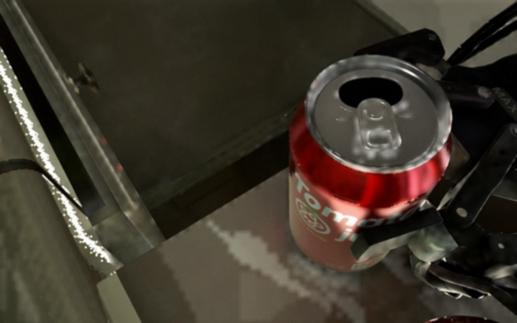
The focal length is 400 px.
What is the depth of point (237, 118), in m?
1.102
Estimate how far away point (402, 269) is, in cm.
24.1
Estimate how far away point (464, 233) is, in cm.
17.2
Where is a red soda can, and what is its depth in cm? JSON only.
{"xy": [342, 186], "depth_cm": 15.0}
